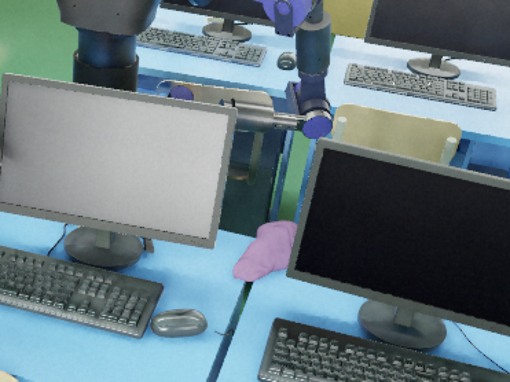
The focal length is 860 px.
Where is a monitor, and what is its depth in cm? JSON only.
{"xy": [46, 144], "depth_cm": 171.6}
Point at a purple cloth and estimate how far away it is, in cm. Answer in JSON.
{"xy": [278, 245], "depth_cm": 178.8}
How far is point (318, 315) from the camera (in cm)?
167.8
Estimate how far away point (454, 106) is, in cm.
254.5
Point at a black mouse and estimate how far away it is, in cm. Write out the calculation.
Location: (161, 323)
Endpoints: (149, 323), (207, 323)
Apparent size = 207 - 149 = 58 px
Actual size: about 10.7 cm
Distance from the camera = focal length * actual size / apparent size = 860 * 10.7 / 58 = 158.7 cm
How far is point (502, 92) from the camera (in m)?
2.654
